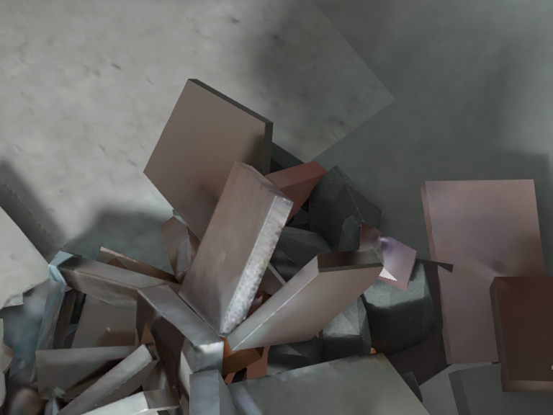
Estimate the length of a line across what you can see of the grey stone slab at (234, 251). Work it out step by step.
Physical size ~ 12.9 cm
Opposite edges: (205, 321), (266, 178)
Apparent size = sqrt((266 - 205)**2 + (321 - 178)**2) = 155 px
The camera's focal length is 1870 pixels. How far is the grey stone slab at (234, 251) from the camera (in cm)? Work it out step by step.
Depth = focal length * physical size / apparent size = 1870 * 12.9 / 155 = 155.6 cm
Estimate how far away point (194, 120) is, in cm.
162.2
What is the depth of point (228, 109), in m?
1.609
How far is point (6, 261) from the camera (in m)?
1.719
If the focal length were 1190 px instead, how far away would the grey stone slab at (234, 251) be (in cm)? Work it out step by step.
Depth = focal length * physical size / apparent size = 1190 * 12.9 / 155 = 99.0 cm
